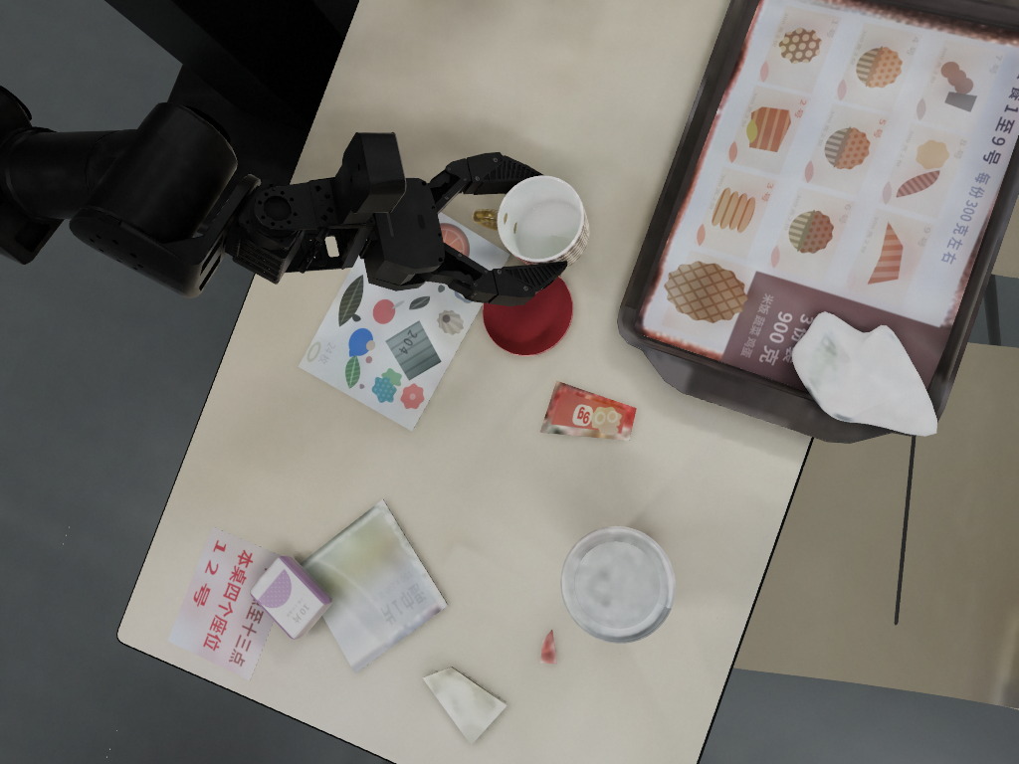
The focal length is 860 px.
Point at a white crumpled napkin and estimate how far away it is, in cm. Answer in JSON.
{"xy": [889, 376], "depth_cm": 72.7}
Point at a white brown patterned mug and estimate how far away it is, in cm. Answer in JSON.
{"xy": [539, 213], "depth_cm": 82.8}
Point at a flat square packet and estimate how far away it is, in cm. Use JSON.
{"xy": [378, 596], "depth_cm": 83.9}
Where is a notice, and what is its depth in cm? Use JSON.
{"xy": [239, 638], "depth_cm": 87.6}
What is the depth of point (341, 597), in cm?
85.4
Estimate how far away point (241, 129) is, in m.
1.431
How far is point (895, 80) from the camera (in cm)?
79.2
